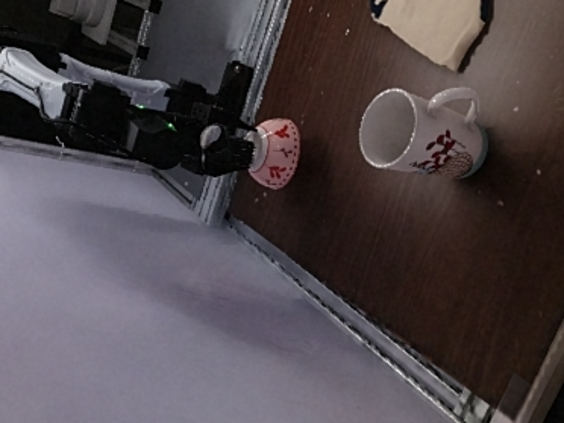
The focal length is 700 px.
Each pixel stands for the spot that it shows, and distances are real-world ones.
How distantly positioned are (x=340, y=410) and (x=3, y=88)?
678 millimetres

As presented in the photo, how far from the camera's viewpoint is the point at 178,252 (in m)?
1.180

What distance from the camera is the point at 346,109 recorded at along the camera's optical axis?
1.085 m

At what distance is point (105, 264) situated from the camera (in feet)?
3.370

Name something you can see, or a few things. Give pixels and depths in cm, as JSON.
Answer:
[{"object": "white mug", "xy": [463, 144], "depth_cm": 82.7}]

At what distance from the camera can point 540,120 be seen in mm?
811

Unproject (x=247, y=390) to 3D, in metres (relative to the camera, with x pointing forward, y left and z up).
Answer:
(0.816, 0.040, -0.210)

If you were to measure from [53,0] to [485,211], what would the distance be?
1.393 metres

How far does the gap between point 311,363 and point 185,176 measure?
637mm

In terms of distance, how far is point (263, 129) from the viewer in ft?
3.592

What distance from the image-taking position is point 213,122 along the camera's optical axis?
102.7 cm

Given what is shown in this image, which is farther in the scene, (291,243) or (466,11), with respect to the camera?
(291,243)

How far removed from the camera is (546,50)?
0.817 metres

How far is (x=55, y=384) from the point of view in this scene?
69.7 centimetres

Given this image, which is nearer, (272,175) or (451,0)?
(451,0)

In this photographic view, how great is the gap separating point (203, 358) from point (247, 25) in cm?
72.3

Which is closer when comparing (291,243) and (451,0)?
(451,0)

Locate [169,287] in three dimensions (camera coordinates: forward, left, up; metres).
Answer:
(1.026, 0.166, -0.112)
